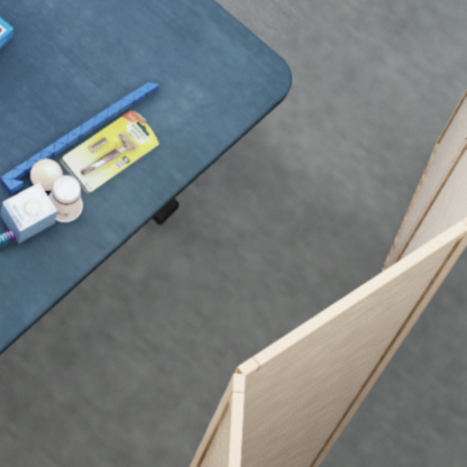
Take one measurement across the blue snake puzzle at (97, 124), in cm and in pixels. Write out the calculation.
Real span ≈ 39.0 cm
Endpoints: (3, 187), (158, 84)
Span in the image = √((158 − 3)² + (187 − 84)²) = 186 px
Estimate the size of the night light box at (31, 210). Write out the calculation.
Real span ≈ 10.2 cm
Endpoints: (6, 225), (50, 200)
Span in the image = √((50 − 6)² + (225 − 200)²) = 51 px
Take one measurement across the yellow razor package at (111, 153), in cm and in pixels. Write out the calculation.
Real span ≈ 9.5 cm
Endpoints: (97, 133), (123, 170)
Span in the image = √((123 − 97)² + (170 − 133)²) = 45 px
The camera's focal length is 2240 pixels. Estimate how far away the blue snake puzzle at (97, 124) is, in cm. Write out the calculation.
Distance = focal length × real span / span in the image = 2240 × 39.0 / 186 = 469.7 cm
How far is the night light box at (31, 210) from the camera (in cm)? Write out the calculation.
Distance = focal length × real span / span in the image = 2240 × 10.2 / 51 = 448.0 cm
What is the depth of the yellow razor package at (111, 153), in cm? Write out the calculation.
Distance = focal length × real span / span in the image = 2240 × 9.5 / 45 = 472.9 cm
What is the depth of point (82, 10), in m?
4.637
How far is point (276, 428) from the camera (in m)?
3.958
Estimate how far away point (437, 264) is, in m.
3.568
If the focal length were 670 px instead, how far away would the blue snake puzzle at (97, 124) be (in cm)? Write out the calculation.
Distance = focal length × real span / span in the image = 670 × 39.0 / 186 = 140.5 cm
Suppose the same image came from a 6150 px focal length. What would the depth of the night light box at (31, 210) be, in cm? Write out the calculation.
Distance = focal length × real span / span in the image = 6150 × 10.2 / 51 = 1230.0 cm
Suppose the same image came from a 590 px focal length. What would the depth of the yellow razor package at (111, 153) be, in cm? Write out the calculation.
Distance = focal length × real span / span in the image = 590 × 9.5 / 45 = 124.6 cm
